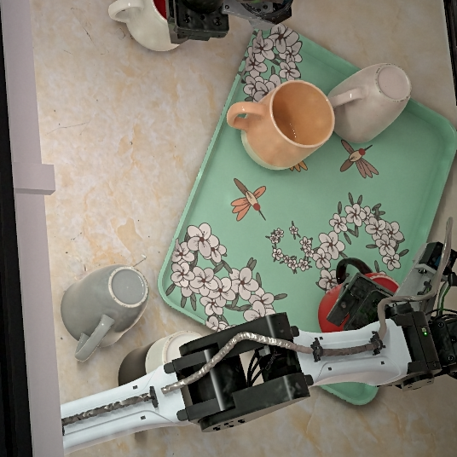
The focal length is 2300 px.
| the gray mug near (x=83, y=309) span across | 8cm |
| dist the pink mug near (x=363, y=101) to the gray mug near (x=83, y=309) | 48cm |
